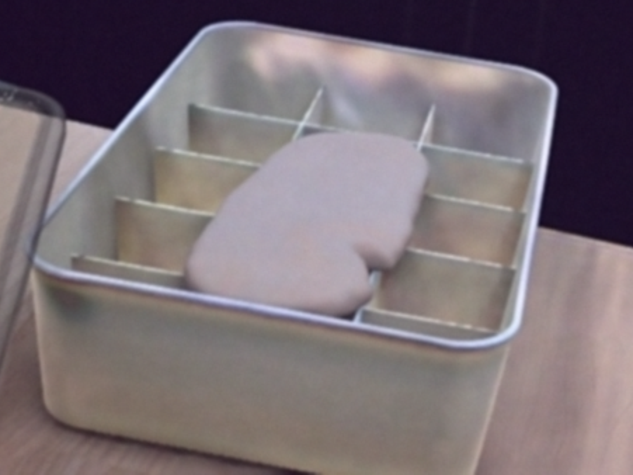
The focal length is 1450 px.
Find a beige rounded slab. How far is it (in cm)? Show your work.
Location: (319, 205)
Opposite edges: (223, 201), (412, 236)
Apparent size = √((412 - 223)² + (236 - 201)²) = 192 px
True size ≈ 8.7 cm
Distance = focal length · true size / apparent size = 1450 · 8.7 / 192 = 65.7 cm
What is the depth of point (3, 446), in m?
0.58
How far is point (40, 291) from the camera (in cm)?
56.5
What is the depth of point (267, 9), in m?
2.12
